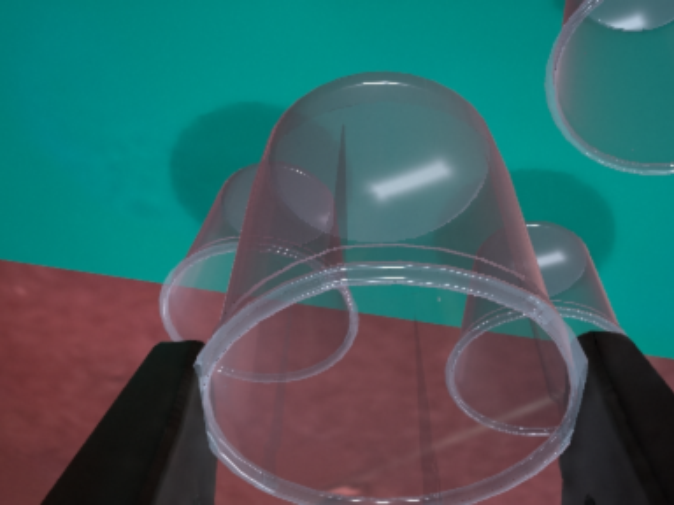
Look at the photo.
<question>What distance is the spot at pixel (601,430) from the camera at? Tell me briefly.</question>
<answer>Depth: 8.7 cm.</answer>
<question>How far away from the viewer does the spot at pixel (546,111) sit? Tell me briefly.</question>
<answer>Close to 21.8 cm.</answer>
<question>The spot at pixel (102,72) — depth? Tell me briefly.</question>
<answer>Close to 22.0 cm.</answer>
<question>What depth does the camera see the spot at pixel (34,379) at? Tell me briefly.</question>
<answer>It's about 30.1 cm away.</answer>
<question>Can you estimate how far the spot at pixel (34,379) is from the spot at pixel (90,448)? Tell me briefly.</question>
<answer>About 23.0 cm.</answer>
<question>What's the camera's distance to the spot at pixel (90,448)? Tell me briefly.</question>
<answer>That's 8.2 cm.</answer>
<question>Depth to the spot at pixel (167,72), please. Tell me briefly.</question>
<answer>About 21.8 cm.</answer>
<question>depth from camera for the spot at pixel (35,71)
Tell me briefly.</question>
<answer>Close to 22.0 cm.</answer>
